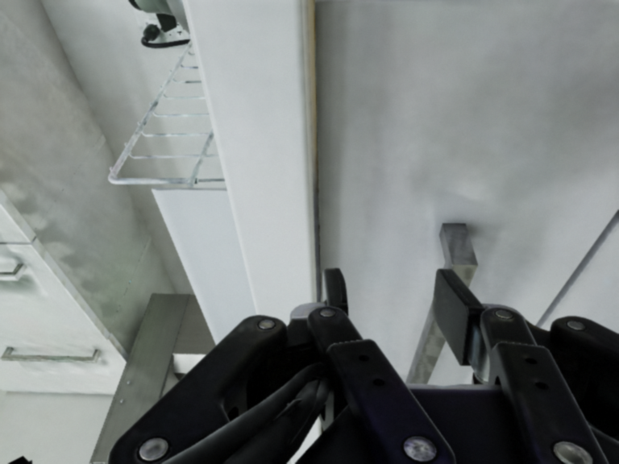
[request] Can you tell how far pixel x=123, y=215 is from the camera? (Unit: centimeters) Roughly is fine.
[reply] 102 cm.
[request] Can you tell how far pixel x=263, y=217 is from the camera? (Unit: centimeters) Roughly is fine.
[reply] 19 cm.
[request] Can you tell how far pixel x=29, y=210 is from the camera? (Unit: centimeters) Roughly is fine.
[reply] 70 cm.
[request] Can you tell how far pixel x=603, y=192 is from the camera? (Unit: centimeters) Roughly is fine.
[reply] 20 cm.
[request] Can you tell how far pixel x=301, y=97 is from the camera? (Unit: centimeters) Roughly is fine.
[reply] 15 cm.
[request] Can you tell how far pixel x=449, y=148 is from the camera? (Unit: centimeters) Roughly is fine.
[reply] 19 cm.
